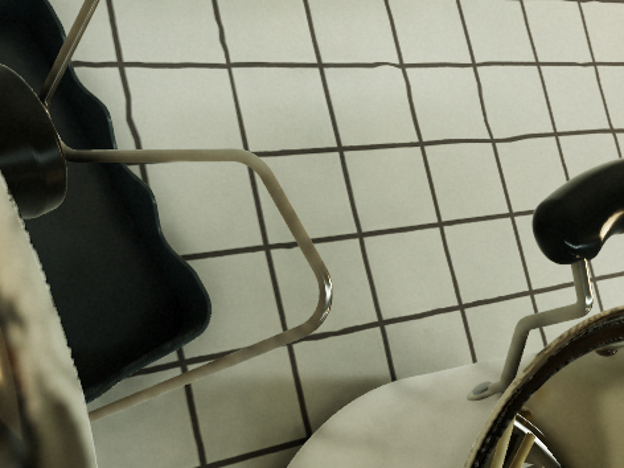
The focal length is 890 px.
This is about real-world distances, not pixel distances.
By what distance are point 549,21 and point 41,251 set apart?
31.5cm

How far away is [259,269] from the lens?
0.36m

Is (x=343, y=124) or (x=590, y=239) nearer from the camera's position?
(x=590, y=239)

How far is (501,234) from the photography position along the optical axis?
43.4cm

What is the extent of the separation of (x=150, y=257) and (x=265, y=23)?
0.12m

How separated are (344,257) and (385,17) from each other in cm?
12.4

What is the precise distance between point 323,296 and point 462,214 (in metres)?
0.24

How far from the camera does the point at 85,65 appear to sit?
0.34 metres

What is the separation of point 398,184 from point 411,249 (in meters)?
0.03

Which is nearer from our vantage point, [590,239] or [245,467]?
[590,239]

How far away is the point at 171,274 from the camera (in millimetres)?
327

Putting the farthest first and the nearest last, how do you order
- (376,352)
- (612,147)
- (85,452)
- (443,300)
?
(612,147), (443,300), (376,352), (85,452)

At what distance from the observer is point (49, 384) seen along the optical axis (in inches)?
4.49

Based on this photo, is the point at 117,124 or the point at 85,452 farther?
the point at 117,124

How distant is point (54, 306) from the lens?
4.85 inches

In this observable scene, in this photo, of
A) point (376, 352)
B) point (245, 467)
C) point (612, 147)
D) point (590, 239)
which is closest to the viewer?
point (590, 239)

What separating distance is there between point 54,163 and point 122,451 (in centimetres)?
14.7

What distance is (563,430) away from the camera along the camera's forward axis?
40.3 centimetres

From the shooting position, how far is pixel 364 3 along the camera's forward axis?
42.2 centimetres

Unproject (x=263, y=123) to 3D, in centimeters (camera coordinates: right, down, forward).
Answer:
(-2.0, -4.7, 37.5)

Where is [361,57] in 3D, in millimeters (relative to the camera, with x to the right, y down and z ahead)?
(23, -82, 413)

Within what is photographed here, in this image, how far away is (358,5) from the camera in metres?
0.42

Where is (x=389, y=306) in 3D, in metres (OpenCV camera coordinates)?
(0.034, 0.031, 0.386)
